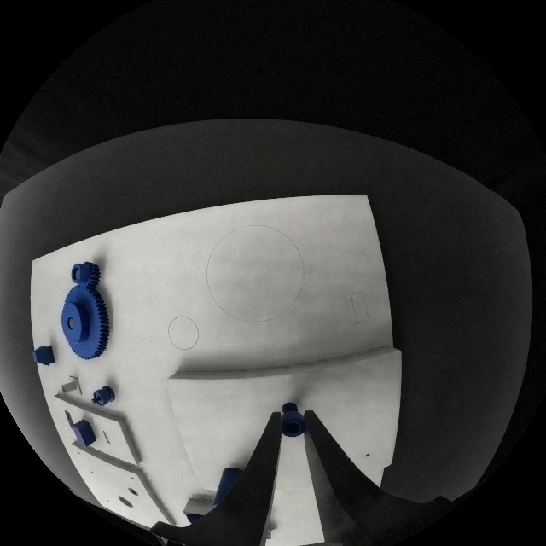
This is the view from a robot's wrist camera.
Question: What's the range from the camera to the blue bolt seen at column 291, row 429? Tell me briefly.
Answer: Its depth is about 84 mm.

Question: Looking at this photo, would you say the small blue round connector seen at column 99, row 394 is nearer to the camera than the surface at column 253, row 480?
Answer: No.

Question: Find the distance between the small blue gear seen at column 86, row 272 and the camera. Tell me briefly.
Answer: About 113 mm.

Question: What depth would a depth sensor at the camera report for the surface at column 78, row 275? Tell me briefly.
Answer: Approximately 109 mm.

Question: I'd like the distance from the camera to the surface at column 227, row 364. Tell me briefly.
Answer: Roughly 119 mm.

